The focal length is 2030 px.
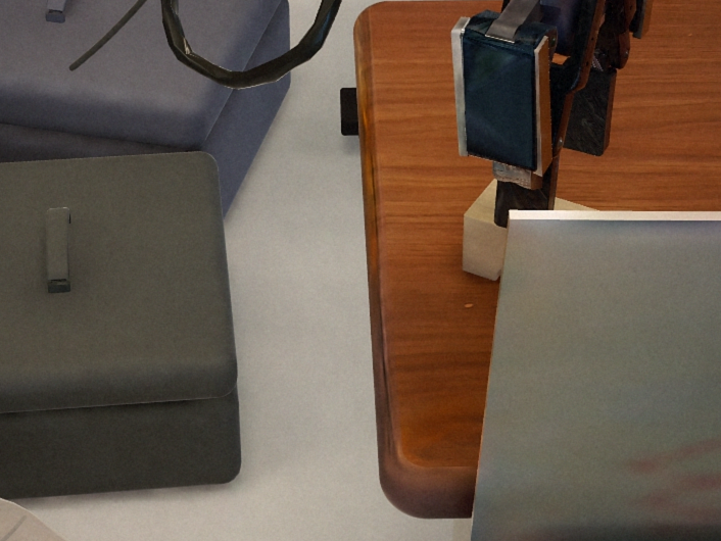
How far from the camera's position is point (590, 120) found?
80.5cm

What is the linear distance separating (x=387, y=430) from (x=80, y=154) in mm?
1298

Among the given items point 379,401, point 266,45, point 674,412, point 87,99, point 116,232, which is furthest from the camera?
point 266,45

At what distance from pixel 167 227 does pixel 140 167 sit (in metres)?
0.100

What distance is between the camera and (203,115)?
6.460ft

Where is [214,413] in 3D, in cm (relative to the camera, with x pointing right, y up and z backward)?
(-12.5, -12.3, -174.6)

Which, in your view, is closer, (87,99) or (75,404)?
(75,404)

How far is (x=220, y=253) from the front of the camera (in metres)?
1.838

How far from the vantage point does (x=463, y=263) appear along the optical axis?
83.1 centimetres

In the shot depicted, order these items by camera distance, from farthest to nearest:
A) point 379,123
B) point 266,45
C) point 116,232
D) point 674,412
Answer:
point 266,45, point 116,232, point 379,123, point 674,412

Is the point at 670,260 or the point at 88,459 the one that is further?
the point at 88,459

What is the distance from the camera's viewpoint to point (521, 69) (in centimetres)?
68.8

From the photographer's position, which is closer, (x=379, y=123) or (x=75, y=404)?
(x=379, y=123)

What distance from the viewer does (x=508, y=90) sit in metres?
0.697

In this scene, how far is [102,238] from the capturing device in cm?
184.8

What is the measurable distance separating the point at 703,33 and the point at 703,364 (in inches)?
14.38

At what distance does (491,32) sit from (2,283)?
116.8cm

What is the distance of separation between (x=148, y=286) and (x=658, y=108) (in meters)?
0.925

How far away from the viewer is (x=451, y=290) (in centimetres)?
82.5

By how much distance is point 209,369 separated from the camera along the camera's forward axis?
5.635ft

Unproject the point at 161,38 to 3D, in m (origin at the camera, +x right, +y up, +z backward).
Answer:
(-0.200, 0.234, -2.047)

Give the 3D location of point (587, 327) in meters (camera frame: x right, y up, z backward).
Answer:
(0.071, -0.018, -0.638)

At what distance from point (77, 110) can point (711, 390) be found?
4.560 feet
